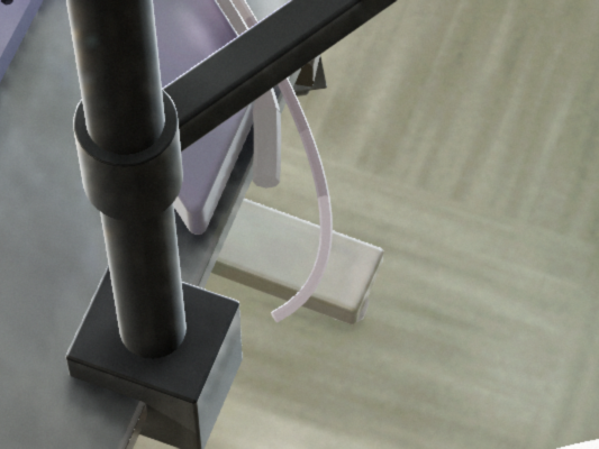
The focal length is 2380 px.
Query: Would you say the surface at x=155, y=72 or the surface at x=170, y=332 is farther from the camera?
Result: The surface at x=170, y=332
Query: Please report the distance between the lens and the surface at x=79, y=143. No need to be exact.
Result: About 100cm
Query: closer one? the surface at x=180, y=294 / the surface at x=123, y=37
Result: The surface at x=123, y=37
Query: Is distance camera to the surface at x=272, y=185 smaller than 60cm? Return a boolean.
Result: False
Query: How far into the scene is the surface at x=177, y=420, counting from the camera? No need to be exact.
Result: About 119cm
Query: How far is the surface at x=180, y=294 located from the surface at x=155, y=72? No need to be exact.
Result: About 21cm
